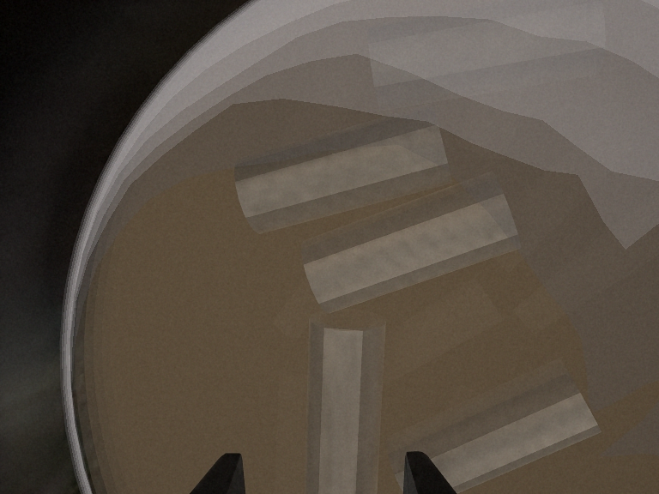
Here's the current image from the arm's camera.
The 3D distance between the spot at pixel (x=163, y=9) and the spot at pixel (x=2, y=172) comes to 3.8 cm.
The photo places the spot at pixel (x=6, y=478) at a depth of 12.5 cm.
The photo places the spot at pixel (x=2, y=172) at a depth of 10.2 cm.
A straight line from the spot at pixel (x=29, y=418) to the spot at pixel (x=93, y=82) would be 7.2 cm long.
